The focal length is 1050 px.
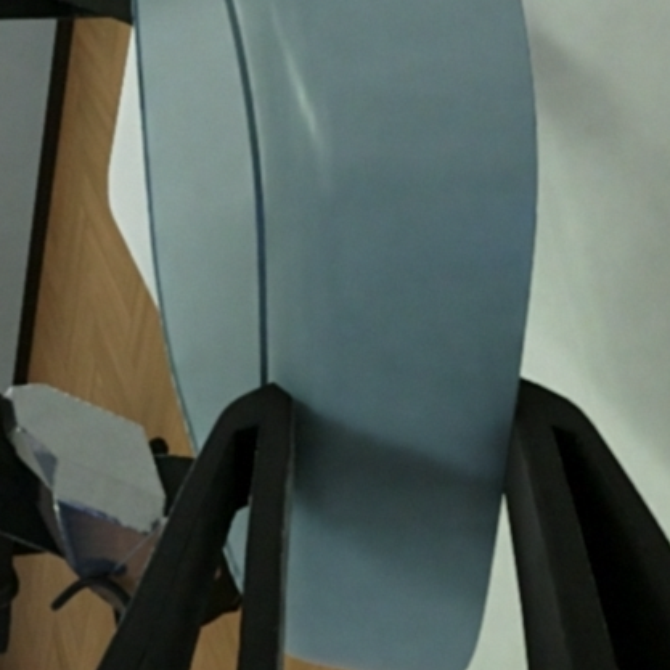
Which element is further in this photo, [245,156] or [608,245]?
[608,245]

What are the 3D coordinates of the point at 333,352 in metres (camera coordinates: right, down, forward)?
(0.000, 0.002, 0.112)

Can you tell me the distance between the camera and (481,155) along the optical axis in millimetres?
101

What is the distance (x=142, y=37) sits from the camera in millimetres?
190

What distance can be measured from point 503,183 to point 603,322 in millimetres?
223

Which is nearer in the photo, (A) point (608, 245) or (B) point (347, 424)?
(B) point (347, 424)

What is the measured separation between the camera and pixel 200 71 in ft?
0.450

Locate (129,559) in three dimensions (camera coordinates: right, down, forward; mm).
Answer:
(-104, 114, 527)

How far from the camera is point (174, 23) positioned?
0.499ft

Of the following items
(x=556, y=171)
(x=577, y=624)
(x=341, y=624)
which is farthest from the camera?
(x=556, y=171)

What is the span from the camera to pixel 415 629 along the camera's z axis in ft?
0.440

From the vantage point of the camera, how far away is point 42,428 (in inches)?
19.55

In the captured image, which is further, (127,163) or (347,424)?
(127,163)

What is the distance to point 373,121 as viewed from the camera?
101 mm

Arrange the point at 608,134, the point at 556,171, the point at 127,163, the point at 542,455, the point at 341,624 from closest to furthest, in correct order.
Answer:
the point at 542,455 → the point at 341,624 → the point at 608,134 → the point at 556,171 → the point at 127,163

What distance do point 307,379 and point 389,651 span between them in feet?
0.146

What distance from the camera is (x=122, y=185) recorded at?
74.8 centimetres

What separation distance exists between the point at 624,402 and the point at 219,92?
21.2 cm

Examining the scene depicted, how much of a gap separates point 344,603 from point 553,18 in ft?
0.815

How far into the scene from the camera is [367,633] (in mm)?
136

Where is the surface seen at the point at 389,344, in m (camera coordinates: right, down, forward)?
(0.006, 0.001, 0.111)

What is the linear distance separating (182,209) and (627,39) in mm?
183
